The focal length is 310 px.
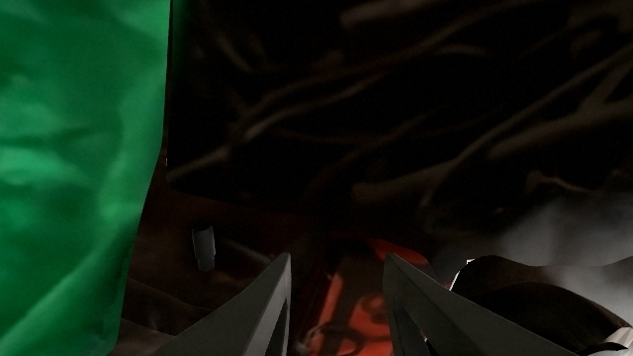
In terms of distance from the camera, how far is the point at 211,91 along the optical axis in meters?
0.115

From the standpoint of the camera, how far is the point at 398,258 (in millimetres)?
99

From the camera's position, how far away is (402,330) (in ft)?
0.299

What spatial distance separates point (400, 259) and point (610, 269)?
34.9cm

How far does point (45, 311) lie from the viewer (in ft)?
0.389

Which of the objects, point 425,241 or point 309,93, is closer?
point 309,93

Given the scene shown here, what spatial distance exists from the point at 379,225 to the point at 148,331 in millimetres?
132

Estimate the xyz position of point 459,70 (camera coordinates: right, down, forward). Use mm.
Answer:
(51, -38, 112)

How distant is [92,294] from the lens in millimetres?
121

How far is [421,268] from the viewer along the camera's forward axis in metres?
0.187

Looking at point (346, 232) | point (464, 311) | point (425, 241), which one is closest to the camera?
point (464, 311)

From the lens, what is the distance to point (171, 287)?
0.218m

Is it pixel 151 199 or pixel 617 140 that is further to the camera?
pixel 151 199

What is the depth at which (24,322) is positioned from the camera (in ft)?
0.384

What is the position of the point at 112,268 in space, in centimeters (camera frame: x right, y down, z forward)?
(-7.8, 3.4, 12.0)

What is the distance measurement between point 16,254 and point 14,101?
2.12 inches

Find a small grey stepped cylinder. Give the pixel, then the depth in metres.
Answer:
(203, 229), 0.190 metres

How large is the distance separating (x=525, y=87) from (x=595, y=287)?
33.0 centimetres
